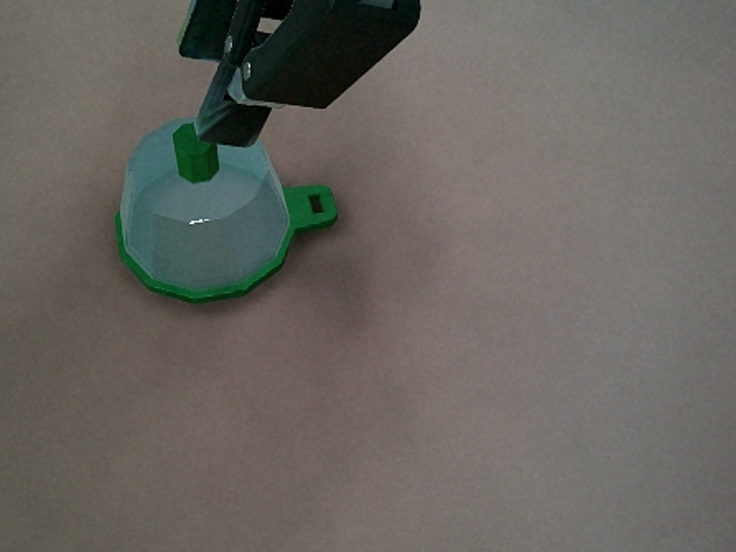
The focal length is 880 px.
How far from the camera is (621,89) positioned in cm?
44.7

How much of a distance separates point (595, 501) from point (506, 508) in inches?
1.30

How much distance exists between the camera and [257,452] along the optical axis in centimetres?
32.8

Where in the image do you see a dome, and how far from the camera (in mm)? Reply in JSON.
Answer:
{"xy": [246, 219], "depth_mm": 343}

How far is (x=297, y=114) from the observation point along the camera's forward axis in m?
0.423

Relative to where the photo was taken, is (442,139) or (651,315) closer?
(651,315)

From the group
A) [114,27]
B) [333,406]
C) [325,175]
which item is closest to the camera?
[333,406]

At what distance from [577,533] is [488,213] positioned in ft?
0.473

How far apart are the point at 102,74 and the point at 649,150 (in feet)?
0.877

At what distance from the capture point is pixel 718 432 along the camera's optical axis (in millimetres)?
347

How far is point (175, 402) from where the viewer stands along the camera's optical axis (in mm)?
337

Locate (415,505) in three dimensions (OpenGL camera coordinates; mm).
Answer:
(17, -83, -322)

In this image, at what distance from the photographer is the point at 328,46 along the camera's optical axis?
233 millimetres

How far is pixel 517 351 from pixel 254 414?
0.109 m

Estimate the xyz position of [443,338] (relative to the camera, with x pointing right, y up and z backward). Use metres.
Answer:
(0.031, -0.025, -0.361)

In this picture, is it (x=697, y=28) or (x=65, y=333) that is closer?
(x=65, y=333)

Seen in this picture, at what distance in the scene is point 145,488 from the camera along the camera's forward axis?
31.8cm

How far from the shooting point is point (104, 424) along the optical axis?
1.082 ft
